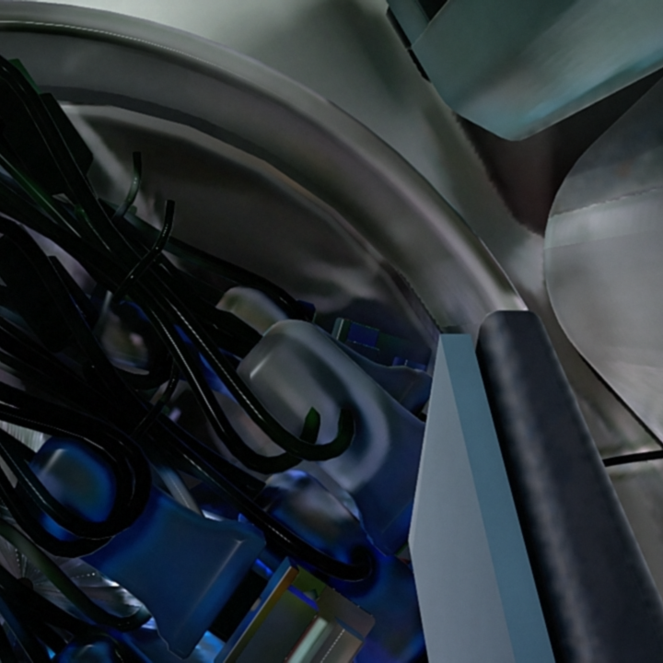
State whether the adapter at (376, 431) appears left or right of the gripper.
Right.

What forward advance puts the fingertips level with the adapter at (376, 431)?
15 cm.

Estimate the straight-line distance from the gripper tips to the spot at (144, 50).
23 cm.

